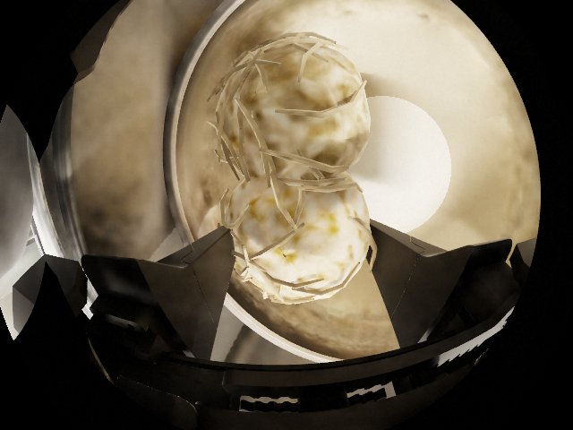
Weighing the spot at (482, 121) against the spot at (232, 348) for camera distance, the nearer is the spot at (482, 121).
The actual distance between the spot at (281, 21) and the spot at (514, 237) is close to 205 mm.
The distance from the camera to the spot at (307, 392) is 29 mm.
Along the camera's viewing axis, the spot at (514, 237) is 80 mm out.
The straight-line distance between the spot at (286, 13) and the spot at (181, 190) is 116 mm.
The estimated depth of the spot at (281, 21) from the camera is 81 mm.
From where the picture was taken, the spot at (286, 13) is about 77 mm away.
